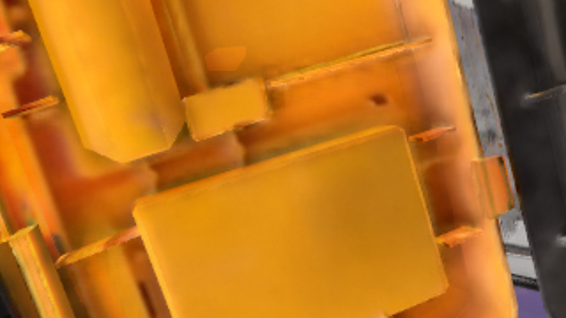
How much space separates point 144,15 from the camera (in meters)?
0.173

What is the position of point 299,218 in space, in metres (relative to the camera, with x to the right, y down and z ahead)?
(0.006, 0.020, 0.180)

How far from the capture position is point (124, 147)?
0.169m

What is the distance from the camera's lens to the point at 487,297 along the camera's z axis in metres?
0.208

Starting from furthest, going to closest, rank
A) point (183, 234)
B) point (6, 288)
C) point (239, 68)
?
point (239, 68) → point (183, 234) → point (6, 288)

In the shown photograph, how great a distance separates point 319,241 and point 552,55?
0.346 ft

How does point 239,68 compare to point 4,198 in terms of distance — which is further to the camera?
point 239,68

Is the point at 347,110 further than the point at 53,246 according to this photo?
Yes

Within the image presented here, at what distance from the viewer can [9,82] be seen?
172 mm

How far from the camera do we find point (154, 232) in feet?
0.552

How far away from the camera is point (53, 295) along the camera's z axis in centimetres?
16.0

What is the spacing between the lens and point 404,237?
18.9 centimetres

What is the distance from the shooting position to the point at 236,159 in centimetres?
19.0

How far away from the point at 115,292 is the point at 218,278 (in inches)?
1.40

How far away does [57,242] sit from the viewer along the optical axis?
0.570ft

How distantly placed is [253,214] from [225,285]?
0.98 inches

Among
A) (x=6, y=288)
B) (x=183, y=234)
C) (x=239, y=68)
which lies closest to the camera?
(x=6, y=288)

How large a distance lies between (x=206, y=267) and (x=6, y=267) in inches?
2.21

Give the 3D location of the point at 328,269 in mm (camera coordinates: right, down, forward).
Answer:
(16, 38, 182)

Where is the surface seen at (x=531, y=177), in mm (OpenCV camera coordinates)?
(89, 7, 188)

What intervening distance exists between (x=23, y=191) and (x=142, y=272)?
0.044 m

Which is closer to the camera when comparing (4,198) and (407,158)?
(4,198)

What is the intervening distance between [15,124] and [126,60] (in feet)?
0.132
